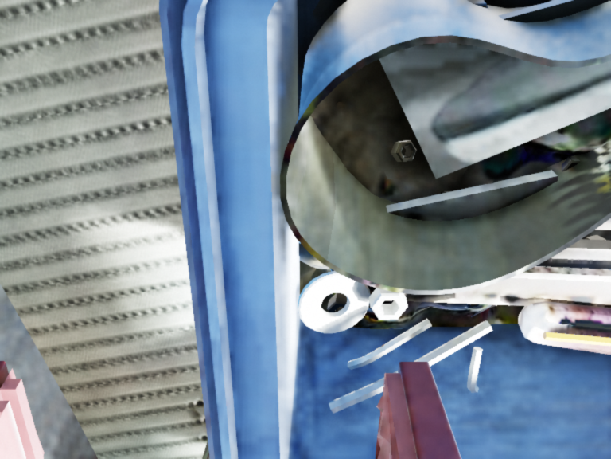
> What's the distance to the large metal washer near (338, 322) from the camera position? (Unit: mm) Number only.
196
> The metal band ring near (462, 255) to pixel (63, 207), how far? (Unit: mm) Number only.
159
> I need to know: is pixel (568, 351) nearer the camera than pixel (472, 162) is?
nope
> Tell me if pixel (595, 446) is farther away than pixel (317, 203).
yep
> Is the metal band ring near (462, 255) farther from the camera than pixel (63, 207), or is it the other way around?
pixel (63, 207)
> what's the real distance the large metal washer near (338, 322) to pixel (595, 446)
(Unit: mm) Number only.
82
